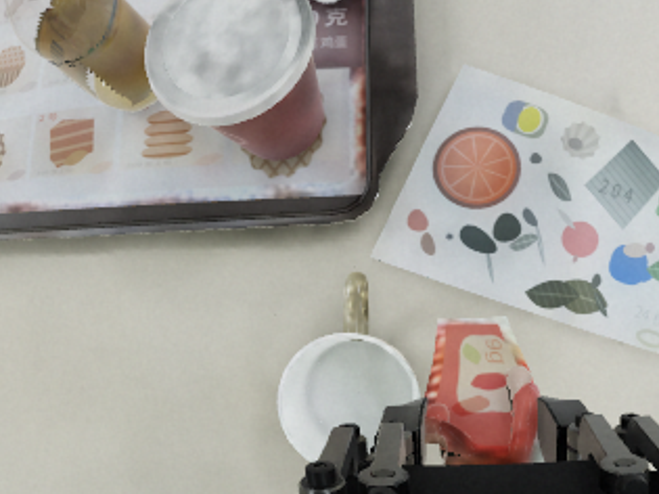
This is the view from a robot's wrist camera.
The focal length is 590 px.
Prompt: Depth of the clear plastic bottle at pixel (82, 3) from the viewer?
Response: 28.4 centimeters

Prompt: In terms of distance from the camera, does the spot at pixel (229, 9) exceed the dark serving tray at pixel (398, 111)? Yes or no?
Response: no

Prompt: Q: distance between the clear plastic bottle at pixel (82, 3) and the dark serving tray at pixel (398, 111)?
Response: 20.6 centimeters

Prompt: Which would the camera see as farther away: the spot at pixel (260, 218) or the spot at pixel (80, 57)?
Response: the spot at pixel (260, 218)

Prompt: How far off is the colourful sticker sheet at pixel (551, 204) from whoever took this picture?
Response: 36.4 centimeters

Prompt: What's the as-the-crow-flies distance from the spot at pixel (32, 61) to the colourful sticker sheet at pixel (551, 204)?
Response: 42.8 centimeters

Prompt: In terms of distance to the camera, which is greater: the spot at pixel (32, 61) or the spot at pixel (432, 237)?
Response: the spot at pixel (32, 61)

